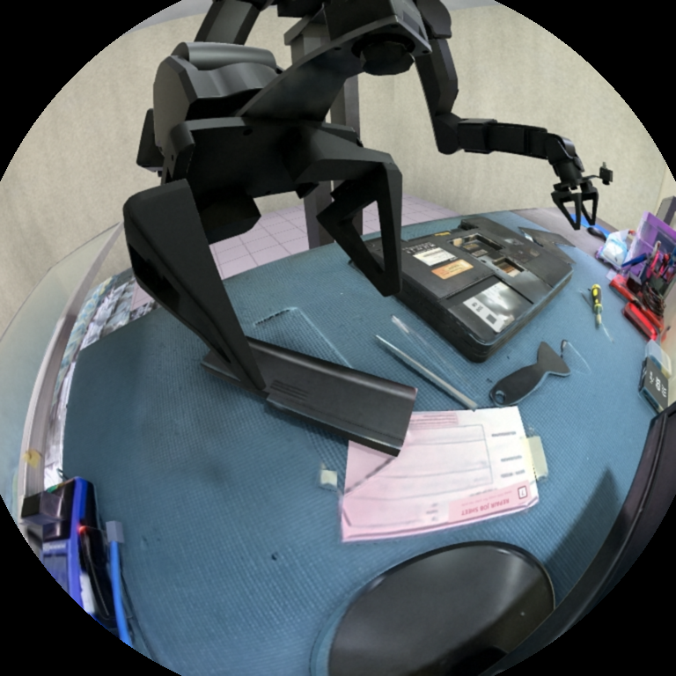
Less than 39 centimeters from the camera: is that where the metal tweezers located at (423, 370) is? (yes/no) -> Yes
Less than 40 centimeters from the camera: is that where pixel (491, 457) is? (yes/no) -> Yes
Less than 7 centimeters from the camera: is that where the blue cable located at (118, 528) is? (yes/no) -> No
